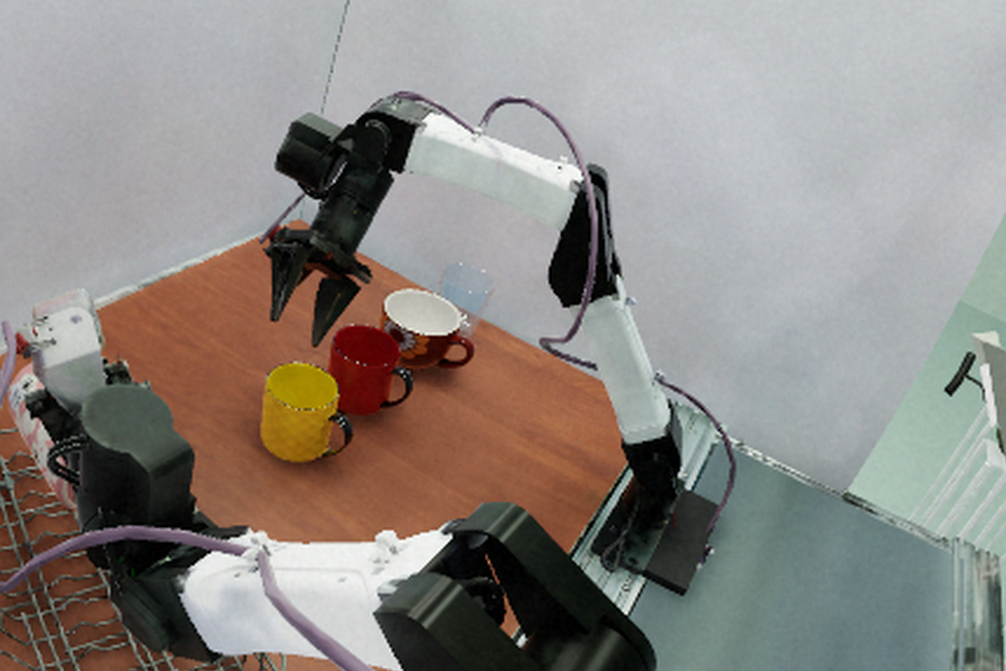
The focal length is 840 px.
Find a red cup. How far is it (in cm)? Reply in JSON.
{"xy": [376, 369], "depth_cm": 100.2}
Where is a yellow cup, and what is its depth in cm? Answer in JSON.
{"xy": [315, 390], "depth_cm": 97.1}
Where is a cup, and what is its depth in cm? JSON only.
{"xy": [430, 317], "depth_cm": 121.1}
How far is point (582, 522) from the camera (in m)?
1.00
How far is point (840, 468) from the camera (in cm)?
122.5
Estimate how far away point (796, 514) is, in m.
1.15
